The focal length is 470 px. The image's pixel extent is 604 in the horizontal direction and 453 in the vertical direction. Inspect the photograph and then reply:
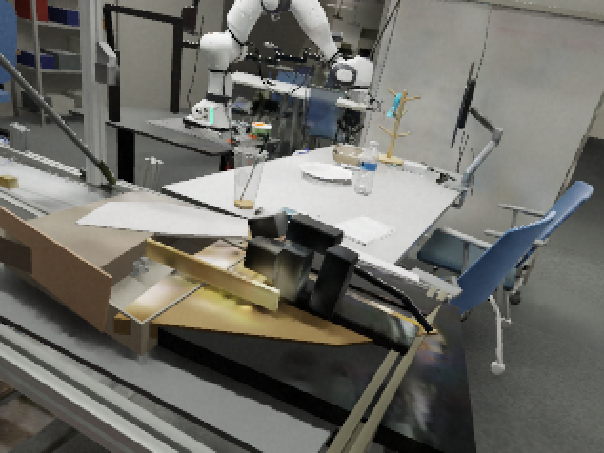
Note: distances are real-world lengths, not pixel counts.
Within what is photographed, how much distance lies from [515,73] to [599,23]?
43.7 centimetres

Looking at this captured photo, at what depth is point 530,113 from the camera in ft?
9.282

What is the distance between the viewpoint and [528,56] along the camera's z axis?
2.776 m

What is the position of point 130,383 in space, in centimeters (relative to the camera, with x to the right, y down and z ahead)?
(-24.0, 22.0, 63.0)

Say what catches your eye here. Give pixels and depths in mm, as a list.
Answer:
- chair (517,238): 1257 mm

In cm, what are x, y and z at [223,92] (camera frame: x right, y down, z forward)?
(-35.1, -59.3, 218.1)

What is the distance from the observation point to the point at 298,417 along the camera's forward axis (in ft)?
2.005

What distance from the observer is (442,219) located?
319.5cm

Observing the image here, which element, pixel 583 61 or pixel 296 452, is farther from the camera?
pixel 583 61

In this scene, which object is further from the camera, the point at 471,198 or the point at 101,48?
the point at 471,198

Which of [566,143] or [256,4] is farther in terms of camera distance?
[566,143]

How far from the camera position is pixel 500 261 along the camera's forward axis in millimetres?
1324

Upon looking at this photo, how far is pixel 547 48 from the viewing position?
8.948 feet

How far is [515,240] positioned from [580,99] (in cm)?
189.5

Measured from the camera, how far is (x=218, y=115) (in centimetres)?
224.5

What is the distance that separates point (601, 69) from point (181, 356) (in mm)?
2840

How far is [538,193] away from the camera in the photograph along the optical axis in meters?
2.898

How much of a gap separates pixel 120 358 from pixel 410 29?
2.891 metres
